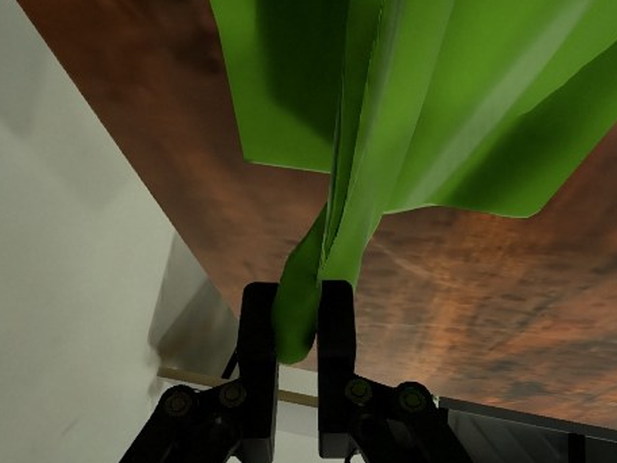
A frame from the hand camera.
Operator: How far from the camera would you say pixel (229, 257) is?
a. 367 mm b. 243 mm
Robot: a
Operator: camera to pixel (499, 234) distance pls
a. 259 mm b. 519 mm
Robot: a
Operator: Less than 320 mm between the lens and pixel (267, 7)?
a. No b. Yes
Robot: b
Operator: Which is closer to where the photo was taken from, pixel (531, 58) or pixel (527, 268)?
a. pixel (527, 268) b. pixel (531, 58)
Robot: b
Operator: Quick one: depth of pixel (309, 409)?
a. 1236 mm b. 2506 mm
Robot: a
